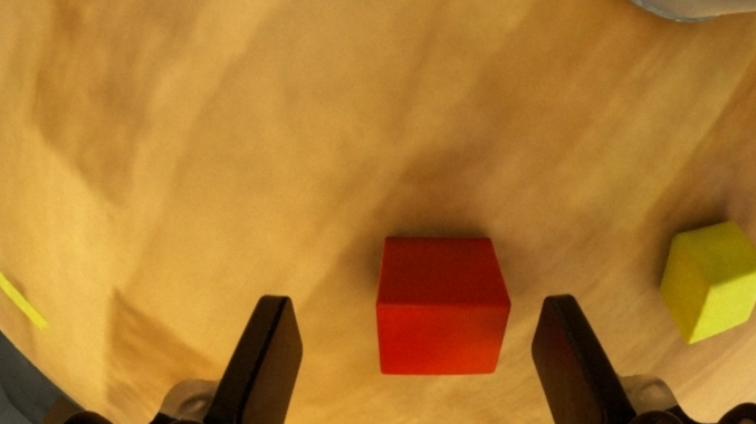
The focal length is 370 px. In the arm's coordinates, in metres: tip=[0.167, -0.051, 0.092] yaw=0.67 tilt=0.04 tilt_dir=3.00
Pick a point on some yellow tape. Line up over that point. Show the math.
Yellow tape: at (31, 315)
Spot straight below the gripper: (418, 254)
Gap right in the image ~ -0.268 m
Gap up in the image ~ -0.084 m
Image right, in the arm's axes = (cos(yaw), sin(yaw)) = (cos(0.67), sin(0.67)) = (0.784, 0.621)
Image up, in the arm's axes = (-sin(yaw), cos(yaw)) = (-0.621, 0.784)
Move = gap right * image right + gap up * image up = -0.268 * (0.784, 0.621) + (-0.084) * (-0.621, 0.784) = (-0.158, -0.232) m
Goal = tip + move = (0.167, -0.051) + (-0.158, -0.232) = (0.009, -0.283) m
Length of the move = sqrt((-0.158)**2 + (-0.232)**2) = 0.281 m
Lined up before moving (within 0.02 m)? 0.281 >= 0.02, so no
